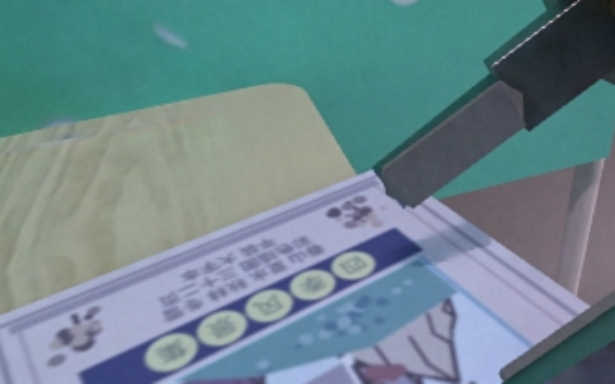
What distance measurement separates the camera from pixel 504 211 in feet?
4.629

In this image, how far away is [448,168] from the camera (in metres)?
0.163

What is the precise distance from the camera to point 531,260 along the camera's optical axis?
1.251m

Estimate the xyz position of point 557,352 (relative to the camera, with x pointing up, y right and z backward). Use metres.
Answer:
(-0.025, 0.039, -0.084)

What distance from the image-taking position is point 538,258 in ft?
4.109

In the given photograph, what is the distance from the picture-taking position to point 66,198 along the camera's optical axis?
10.46 inches

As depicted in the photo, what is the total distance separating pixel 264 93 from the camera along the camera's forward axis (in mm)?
336

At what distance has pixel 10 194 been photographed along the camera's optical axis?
274 mm

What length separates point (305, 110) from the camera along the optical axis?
1.025 ft

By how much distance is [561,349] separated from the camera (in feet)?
0.277
